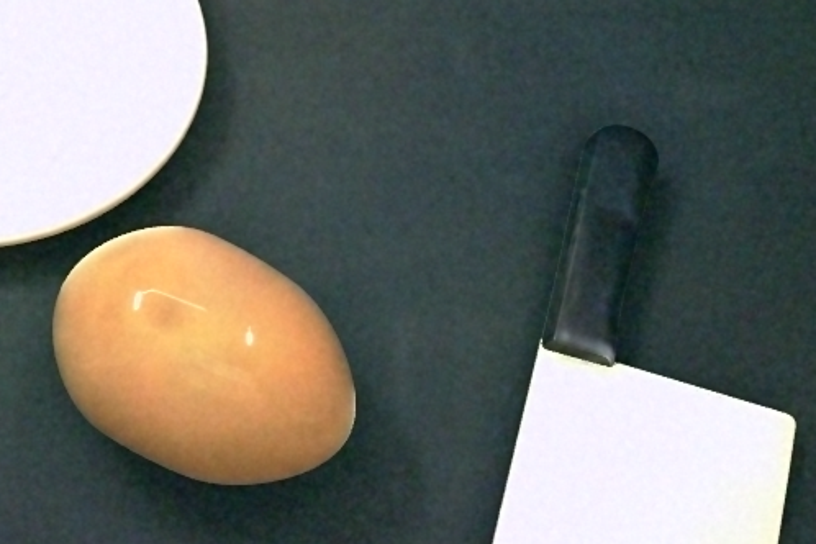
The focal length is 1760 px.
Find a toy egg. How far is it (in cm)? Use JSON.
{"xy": [223, 344], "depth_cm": 30.4}
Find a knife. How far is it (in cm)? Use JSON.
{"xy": [566, 520], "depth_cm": 33.2}
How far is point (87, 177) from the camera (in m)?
0.357
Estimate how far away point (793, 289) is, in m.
0.370
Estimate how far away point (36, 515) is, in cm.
32.9
